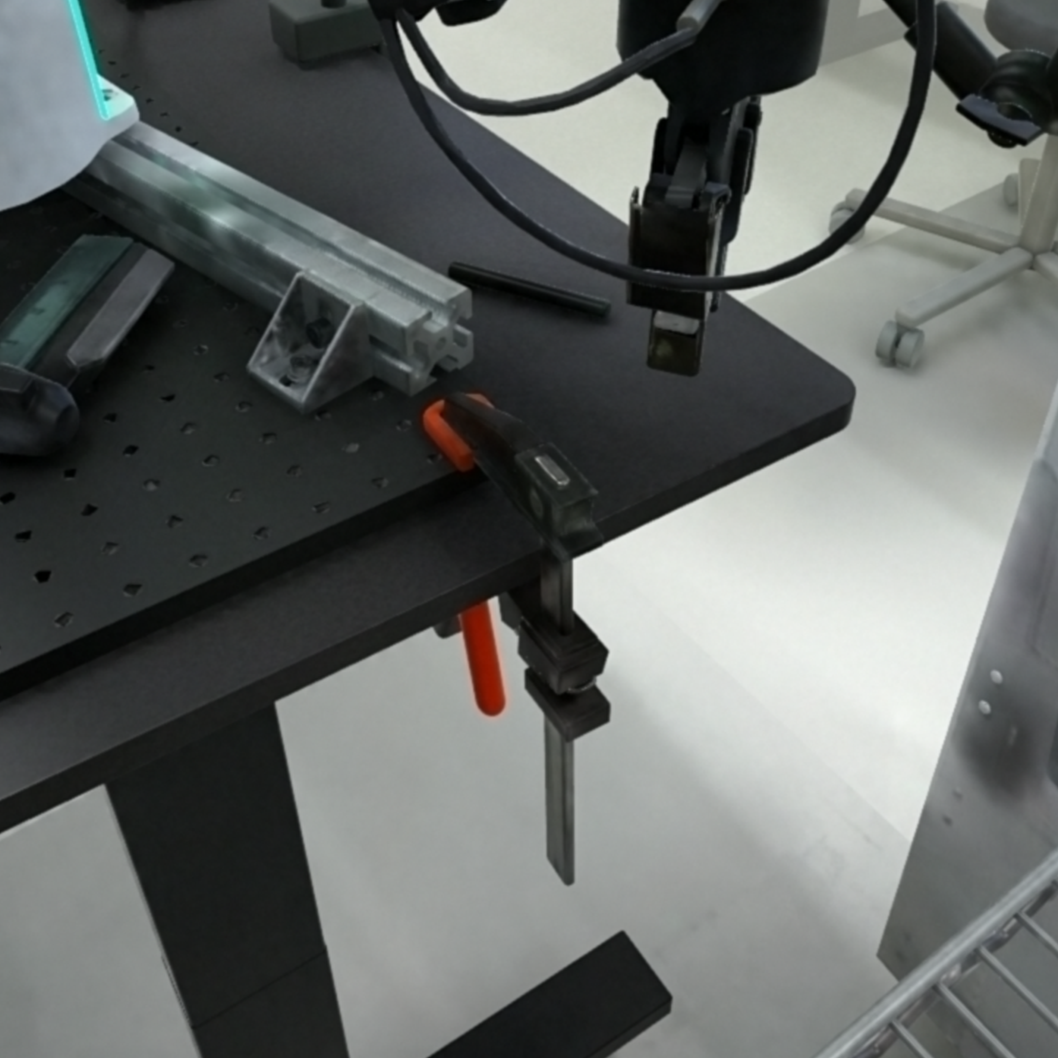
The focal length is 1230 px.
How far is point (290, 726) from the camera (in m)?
1.33
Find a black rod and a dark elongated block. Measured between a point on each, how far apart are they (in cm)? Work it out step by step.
Black rod: pixel (476, 274), depth: about 62.5 cm
Dark elongated block: pixel (98, 301), depth: about 55.9 cm
Difference across the image: about 17.2 cm
Depth difference = 62.5 - 55.9 = 6.6 cm
Straight-line distance = sqrt(difference across the image^2 + depth difference^2) = sqrt(17.2^2 + 6.6^2) = 18.4 cm
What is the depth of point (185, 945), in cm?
61.7
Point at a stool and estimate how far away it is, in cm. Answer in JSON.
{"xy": [1039, 219], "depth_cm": 186.8}
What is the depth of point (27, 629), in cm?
43.2
